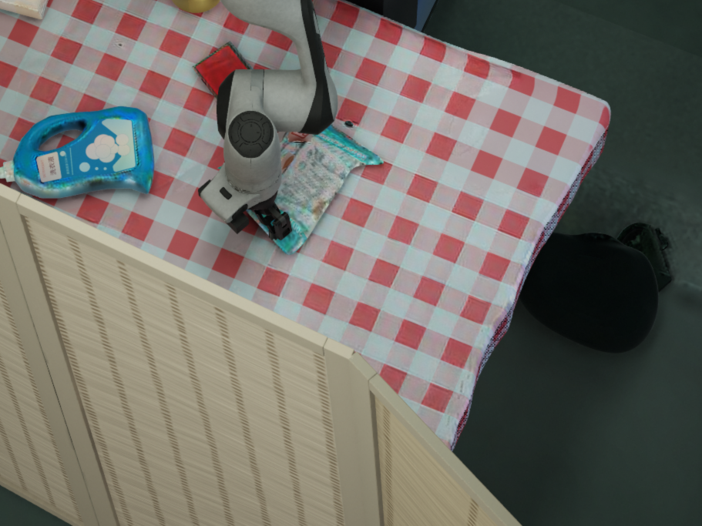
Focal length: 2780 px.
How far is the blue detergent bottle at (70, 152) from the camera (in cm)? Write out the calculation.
Actual size: about 22.6 cm
Endpoints: (13, 155), (153, 149)
Size in pixels = sqrt((153 - 13)^2 + (155 - 149)^2) = 140 px
Depth = focal length * actual size / size in pixels = 2780 * 22.6 / 140 = 448.8 cm
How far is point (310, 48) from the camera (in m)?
4.192
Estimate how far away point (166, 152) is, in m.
4.563
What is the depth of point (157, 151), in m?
4.564
